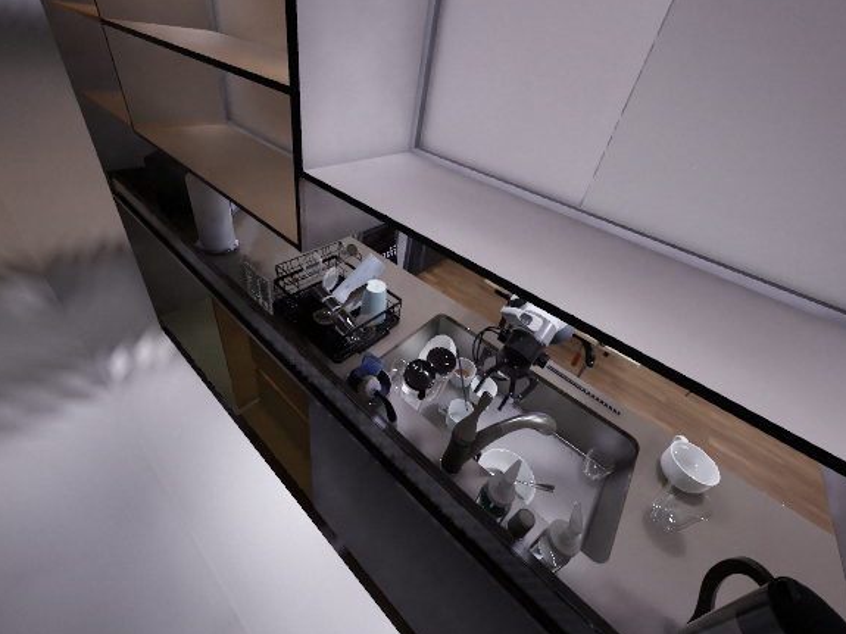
What distance is the clear glass at (681, 515) from the camera at? In cm, please. Number only. 74.5
How far back from the lens is the pale rectangular panel at (523, 49)? In cm, please. Number only. 60.2
camera to the faucet spout at (481, 442) distance pls
In cm, please. Number only. 77.4
Let me know the length of the clear glass at (681, 515). In cm, please. Number only. 13.2
